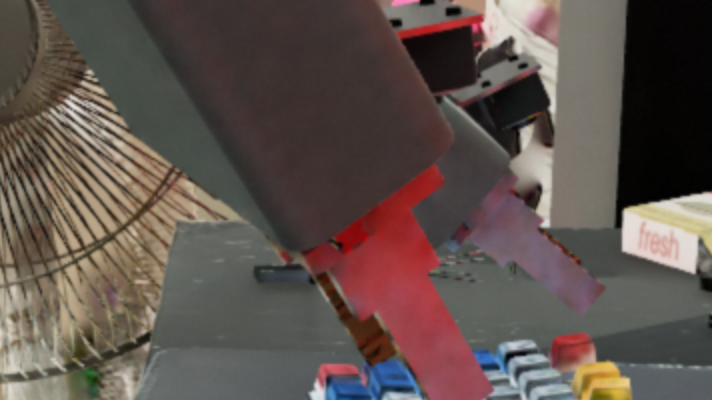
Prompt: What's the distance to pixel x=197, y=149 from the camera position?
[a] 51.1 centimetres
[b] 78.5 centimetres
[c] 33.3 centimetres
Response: a

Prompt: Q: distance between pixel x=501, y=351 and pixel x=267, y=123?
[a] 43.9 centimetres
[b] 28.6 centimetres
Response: a

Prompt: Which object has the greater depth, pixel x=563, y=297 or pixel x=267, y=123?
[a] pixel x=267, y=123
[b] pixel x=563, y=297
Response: b

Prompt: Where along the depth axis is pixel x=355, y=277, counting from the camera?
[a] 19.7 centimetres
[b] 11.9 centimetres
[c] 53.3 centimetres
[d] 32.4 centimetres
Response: c

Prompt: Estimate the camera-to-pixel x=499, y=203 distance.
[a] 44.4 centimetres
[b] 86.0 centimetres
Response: b

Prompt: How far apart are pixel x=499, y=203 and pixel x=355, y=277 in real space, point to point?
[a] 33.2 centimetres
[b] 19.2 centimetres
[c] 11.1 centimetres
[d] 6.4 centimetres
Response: a

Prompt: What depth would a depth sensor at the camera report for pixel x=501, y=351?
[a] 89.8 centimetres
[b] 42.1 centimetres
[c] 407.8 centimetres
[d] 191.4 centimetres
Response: a

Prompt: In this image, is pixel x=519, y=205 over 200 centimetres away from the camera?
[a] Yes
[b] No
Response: b

